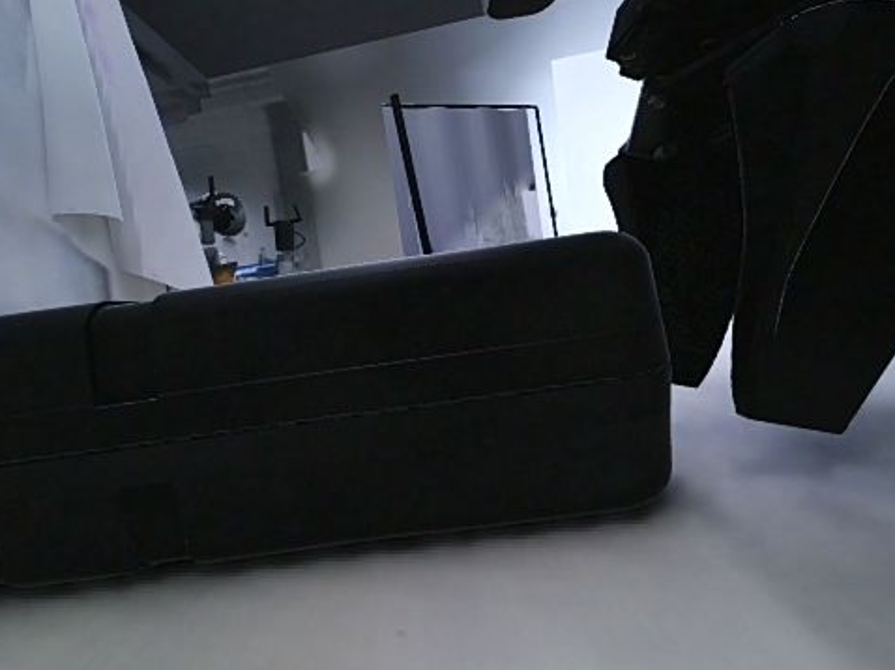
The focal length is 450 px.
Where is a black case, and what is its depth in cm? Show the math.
Location: (437, 438)
Endpoints: (220, 284), (256, 555)
Apparent size = √((256 - 220)² + (555 - 284)²) = 273 px
Actual size ≈ 5.4 cm
Distance from the camera = focal length · actual size / apparent size = 450 · 5.4 / 273 = 8.9 cm
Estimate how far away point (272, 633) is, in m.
0.071
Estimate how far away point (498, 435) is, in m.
0.085
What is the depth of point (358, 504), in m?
0.087
